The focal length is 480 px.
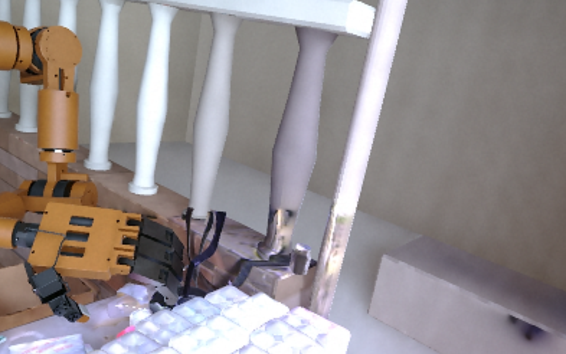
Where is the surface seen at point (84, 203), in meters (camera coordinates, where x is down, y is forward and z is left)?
(0.057, 1.034, 0.425)

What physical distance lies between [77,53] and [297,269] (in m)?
0.681

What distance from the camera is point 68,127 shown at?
104.8 centimetres

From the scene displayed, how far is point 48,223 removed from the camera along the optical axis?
0.806 meters

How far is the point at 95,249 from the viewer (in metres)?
0.798

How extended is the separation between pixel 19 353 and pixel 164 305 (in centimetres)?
26.1

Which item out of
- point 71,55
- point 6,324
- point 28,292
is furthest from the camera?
point 28,292

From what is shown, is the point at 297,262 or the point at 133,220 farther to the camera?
the point at 297,262

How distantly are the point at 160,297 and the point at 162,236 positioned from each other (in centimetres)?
20.2

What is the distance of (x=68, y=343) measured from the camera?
84.3 centimetres

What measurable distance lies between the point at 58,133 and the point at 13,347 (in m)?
0.439

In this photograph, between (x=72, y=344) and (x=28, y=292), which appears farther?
(x=28, y=292)

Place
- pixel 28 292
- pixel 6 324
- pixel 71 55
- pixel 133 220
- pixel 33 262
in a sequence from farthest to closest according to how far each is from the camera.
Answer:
1. pixel 28 292
2. pixel 6 324
3. pixel 71 55
4. pixel 133 220
5. pixel 33 262

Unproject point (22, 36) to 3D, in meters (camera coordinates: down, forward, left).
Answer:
(-0.292, 1.024, 0.545)

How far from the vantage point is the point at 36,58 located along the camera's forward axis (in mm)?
1054

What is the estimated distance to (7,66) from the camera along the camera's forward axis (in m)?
1.023

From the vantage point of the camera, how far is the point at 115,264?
31.22 inches

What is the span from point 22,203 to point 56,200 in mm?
63

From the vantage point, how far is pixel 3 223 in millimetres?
784

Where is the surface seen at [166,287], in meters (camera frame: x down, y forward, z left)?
(0.193, 0.839, 0.204)

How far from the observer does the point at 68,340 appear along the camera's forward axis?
854 mm

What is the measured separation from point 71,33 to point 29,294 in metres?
0.835

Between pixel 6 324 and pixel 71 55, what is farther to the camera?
pixel 6 324
